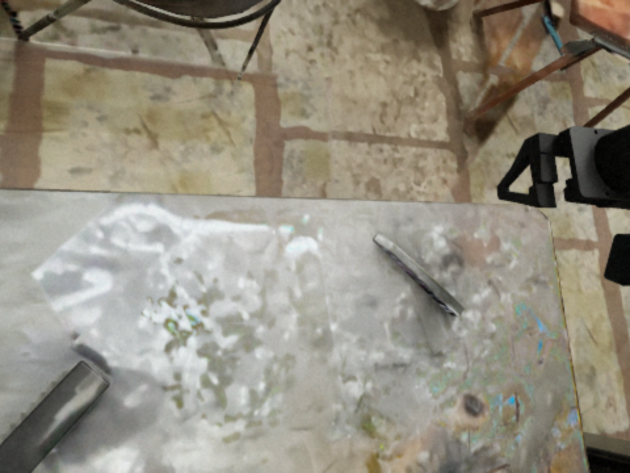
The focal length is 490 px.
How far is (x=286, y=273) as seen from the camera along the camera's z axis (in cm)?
57.2

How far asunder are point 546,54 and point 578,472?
1.721 meters

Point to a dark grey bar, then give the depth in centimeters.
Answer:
[82, 379], 44.5 centimeters

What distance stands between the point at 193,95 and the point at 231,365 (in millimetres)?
1048

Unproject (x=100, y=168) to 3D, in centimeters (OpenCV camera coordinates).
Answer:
(-55.8, -17.6, 126.0)

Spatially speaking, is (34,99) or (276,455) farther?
(34,99)

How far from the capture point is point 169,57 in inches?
54.55

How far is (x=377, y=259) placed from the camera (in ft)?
2.025

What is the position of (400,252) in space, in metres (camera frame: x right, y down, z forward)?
(0.107, 0.021, 0.615)

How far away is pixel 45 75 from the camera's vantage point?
4.123 ft

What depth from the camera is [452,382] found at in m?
0.620

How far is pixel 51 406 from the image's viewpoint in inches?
17.03

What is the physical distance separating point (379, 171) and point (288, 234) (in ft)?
3.361

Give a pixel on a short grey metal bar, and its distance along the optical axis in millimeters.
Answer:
(446, 302), 623 millimeters

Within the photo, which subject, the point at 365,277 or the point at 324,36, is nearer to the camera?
the point at 365,277

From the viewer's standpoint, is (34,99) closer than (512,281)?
No

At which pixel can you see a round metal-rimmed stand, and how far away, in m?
[253,16], 0.854 m

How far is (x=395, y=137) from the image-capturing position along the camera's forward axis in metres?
1.604

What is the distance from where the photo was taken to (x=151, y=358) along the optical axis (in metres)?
0.503

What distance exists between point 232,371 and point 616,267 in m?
0.382
